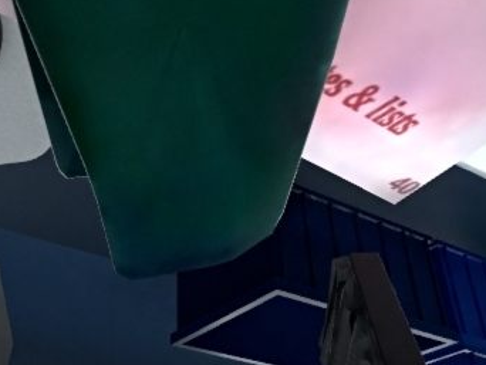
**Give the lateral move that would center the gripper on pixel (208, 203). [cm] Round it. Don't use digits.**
right one centimetre

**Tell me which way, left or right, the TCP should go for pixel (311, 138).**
right

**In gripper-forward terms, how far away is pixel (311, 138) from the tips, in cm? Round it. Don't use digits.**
nine centimetres

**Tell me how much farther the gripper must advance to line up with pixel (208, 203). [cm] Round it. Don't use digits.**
four centimetres

